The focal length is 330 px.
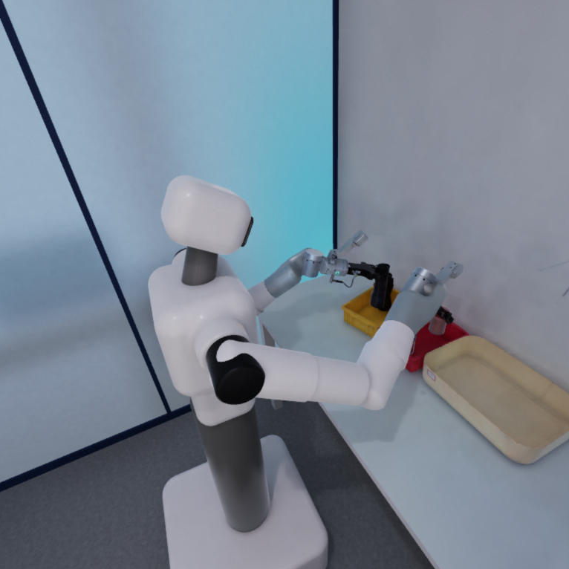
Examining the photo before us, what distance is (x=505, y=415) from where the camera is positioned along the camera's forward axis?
0.902 m

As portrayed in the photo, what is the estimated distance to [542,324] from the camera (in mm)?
919

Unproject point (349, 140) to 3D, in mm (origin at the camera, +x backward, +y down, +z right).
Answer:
(-1451, -640, 288)

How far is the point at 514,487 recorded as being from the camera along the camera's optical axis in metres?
0.753

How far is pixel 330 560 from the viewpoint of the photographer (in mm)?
1255

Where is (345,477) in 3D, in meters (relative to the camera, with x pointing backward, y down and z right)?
(-1.511, 0.896, 0.280)

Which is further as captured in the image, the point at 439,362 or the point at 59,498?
the point at 59,498

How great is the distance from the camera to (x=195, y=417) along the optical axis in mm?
845

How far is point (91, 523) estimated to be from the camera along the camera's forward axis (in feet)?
4.695

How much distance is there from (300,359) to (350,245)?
56.1 centimetres

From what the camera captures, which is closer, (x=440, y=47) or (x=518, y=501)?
(x=518, y=501)

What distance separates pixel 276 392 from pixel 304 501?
0.909 m

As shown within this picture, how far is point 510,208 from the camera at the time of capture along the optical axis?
0.906 m

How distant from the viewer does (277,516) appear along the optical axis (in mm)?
1168

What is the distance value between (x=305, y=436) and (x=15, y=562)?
1.310m

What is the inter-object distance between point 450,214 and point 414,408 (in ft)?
2.092

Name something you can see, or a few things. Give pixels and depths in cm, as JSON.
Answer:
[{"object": "cream plastic tub", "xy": [471, 381], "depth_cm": 100.9}, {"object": "black garbage bag roll", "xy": [376, 303], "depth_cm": 117.2}]

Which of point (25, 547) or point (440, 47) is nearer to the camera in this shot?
point (440, 47)
